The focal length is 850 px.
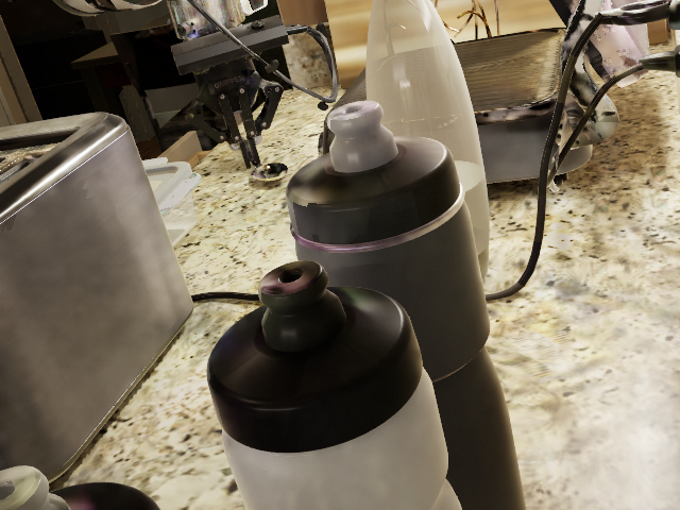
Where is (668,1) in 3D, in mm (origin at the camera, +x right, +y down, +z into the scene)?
(237, -183, 612)

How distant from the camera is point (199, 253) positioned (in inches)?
35.50

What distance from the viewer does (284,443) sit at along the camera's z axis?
24.3 centimetres

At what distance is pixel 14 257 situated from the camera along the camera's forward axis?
0.55 m

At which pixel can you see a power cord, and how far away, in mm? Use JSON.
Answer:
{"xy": [545, 157], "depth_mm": 664}

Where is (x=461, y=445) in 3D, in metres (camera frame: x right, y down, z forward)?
(0.050, 0.078, 0.345)

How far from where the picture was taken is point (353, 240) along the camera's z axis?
305 millimetres

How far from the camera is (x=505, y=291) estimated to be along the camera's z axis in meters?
0.68

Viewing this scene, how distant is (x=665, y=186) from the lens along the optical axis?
78.6 centimetres

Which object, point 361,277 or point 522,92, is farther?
point 522,92

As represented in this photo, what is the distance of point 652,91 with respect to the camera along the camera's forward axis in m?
1.01

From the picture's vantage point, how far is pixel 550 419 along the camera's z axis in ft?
1.76

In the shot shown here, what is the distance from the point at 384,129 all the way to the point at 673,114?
2.364 ft

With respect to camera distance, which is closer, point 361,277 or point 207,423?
point 361,277

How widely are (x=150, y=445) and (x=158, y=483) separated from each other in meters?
0.05

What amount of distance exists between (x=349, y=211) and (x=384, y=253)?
2.0 centimetres

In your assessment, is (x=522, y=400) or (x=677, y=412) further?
(x=522, y=400)

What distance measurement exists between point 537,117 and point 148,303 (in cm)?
39.6
